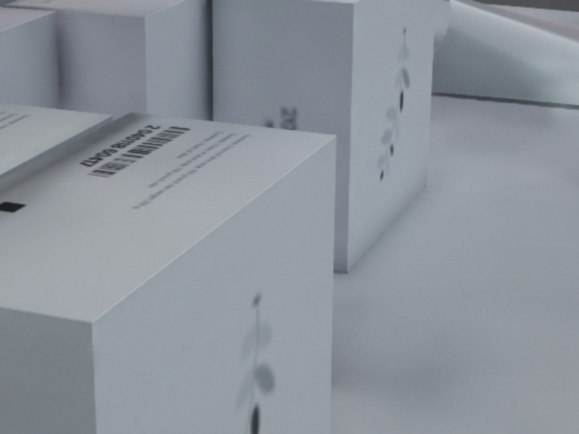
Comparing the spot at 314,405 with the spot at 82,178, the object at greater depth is the spot at 314,405.
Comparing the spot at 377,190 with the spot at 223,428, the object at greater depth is the spot at 377,190.
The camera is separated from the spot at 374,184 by 18.3 in.
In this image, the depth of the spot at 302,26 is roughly 16.8 in.
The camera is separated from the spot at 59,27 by 15.9 in.
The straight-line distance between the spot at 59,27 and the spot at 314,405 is 6.5 in.
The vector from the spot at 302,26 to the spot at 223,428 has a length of 8.2 in.
